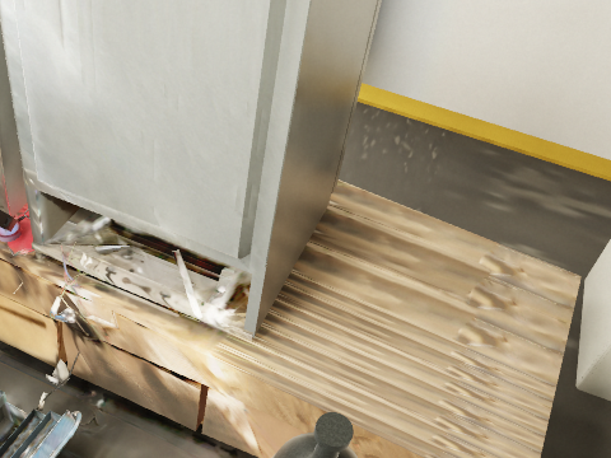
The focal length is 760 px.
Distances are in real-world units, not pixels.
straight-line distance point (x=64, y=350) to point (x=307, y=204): 0.98 metres
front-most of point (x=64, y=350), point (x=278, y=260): point (x=278, y=260)
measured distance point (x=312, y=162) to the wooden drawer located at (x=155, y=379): 0.85 metres
